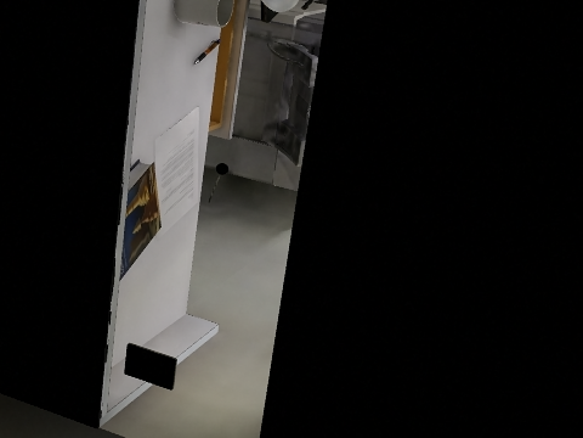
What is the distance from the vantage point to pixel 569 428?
1.809 metres

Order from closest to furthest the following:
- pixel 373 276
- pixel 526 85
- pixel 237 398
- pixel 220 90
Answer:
pixel 526 85
pixel 373 276
pixel 237 398
pixel 220 90

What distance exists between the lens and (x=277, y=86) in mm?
3333

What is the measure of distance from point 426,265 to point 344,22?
1.513ft

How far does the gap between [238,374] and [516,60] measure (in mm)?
1207

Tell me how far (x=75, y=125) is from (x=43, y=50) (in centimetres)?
16.3

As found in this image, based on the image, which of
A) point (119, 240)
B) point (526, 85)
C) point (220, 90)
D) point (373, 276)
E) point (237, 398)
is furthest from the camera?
point (220, 90)

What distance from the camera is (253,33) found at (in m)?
3.366

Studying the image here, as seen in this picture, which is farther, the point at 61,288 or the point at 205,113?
the point at 205,113

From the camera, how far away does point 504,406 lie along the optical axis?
1845mm

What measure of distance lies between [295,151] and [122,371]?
3.491 feet

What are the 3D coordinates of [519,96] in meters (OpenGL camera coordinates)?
(0.383, 0.206, -1.693)

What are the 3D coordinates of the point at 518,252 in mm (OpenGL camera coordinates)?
(397, -59, -1762)

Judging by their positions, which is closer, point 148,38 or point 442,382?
point 442,382

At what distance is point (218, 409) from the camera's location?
2.375m

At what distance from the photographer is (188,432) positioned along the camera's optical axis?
2.262 meters

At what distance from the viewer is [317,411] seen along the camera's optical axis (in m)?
1.998

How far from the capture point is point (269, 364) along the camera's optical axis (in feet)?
8.618

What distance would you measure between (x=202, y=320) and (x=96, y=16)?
105.2 cm

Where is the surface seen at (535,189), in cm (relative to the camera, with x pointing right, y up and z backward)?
(41.7, 5.1, -172.2)

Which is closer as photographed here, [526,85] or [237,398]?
[526,85]

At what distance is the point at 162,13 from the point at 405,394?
0.984m

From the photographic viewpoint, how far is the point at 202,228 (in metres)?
3.513
